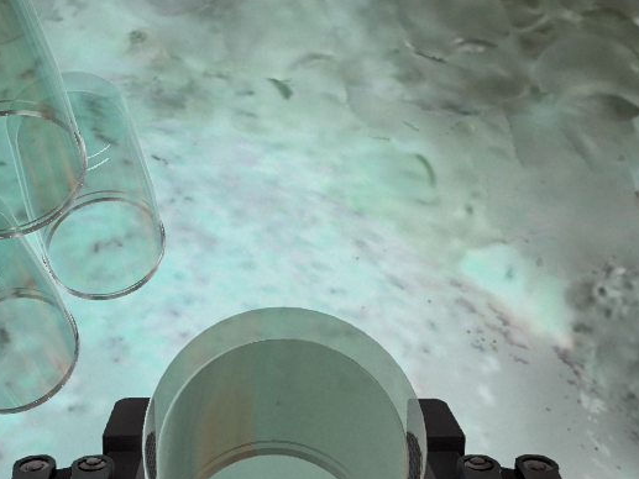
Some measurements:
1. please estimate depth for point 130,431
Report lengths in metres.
0.155 metres
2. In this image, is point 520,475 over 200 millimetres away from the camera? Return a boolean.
False
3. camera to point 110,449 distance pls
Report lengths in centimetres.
15.4 centimetres
